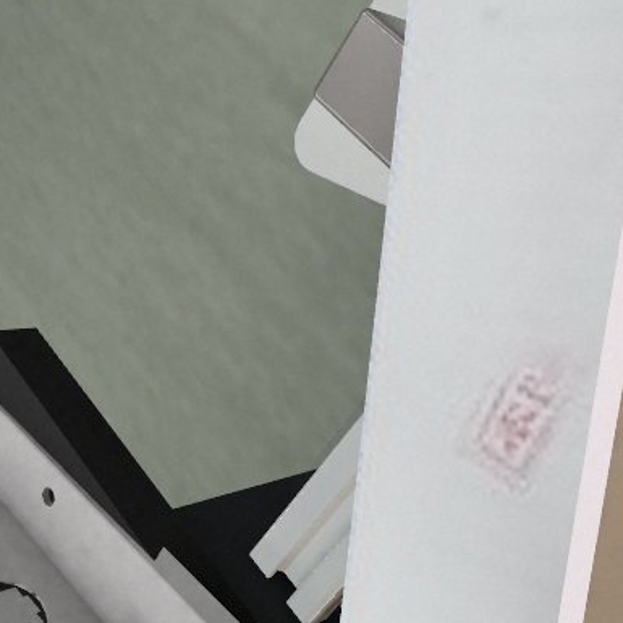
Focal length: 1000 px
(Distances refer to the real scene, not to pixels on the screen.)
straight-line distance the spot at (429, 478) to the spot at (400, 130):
8.1 centimetres
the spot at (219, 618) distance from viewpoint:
26.3 centimetres
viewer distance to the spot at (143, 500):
29.2 centimetres
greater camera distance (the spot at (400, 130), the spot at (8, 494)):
The spot at (8, 494)
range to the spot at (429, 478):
23.6 centimetres
